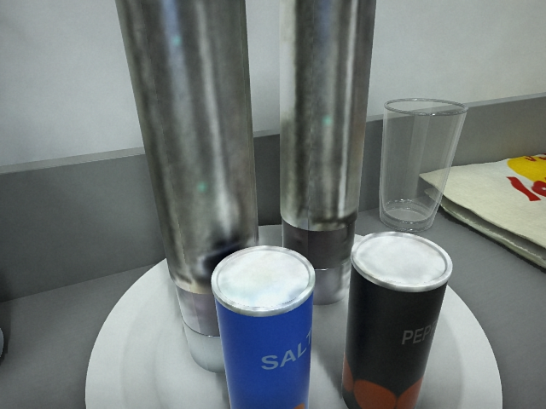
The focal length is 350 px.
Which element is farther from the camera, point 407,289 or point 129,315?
point 129,315

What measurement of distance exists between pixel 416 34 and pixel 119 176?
30.1 centimetres

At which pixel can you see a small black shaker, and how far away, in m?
(382, 274), 0.137 m

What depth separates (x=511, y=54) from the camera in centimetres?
39.5

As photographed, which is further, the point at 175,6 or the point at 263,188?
the point at 263,188

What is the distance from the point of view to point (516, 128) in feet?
1.39

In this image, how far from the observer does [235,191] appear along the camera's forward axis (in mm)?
152

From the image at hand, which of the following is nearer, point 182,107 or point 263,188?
point 182,107

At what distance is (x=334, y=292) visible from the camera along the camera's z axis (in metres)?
0.24

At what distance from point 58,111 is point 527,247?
387 mm

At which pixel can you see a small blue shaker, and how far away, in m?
(260,334), 0.125 m

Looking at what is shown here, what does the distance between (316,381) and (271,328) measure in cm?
9.1

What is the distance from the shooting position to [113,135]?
26.1 centimetres

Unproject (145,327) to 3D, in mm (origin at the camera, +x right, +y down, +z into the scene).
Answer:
(-81, 79, 220)

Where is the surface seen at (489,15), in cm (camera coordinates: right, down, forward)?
(22.5, -19.7, 36.0)

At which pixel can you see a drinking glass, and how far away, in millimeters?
(410,207), 317 millimeters

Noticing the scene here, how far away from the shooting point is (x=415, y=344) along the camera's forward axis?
14.3cm

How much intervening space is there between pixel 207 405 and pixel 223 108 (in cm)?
15.1

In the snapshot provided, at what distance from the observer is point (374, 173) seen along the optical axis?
35.8 centimetres

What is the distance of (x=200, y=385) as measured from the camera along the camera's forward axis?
0.19 m
